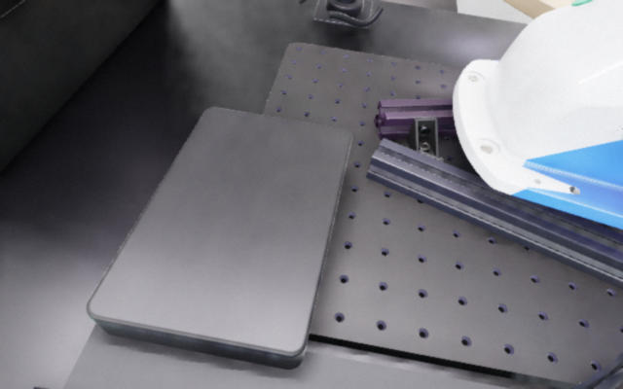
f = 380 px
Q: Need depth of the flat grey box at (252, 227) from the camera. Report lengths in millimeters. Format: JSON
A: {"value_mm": 220}
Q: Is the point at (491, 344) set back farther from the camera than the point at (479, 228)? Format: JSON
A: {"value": false}
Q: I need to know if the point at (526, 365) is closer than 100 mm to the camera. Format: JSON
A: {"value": false}
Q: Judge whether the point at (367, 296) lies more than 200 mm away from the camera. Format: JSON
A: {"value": true}
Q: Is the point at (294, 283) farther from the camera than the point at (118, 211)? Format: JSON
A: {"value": false}
